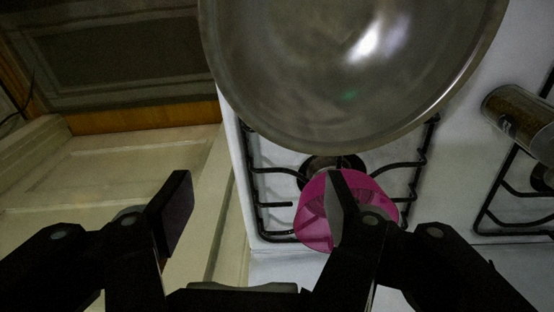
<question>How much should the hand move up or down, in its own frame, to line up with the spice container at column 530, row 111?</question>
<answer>Up: 6 mm.</answer>
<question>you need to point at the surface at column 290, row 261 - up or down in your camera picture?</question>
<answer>Down.</answer>
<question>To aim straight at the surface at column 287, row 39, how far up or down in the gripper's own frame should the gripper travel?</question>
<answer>Up: 67 mm.</answer>
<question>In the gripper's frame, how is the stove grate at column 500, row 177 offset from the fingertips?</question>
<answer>Right: 308 mm, then down: 103 mm, then forward: 198 mm.</answer>
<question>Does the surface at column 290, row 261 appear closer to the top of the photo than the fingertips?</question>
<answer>No.</answer>
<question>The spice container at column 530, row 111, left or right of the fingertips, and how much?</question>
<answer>Right: 240 mm.</answer>
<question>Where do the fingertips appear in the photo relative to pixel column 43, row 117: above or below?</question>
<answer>Below.</answer>
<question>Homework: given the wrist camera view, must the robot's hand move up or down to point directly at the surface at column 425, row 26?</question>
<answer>Up.</answer>
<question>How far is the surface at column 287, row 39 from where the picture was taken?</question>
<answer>239 mm.</answer>
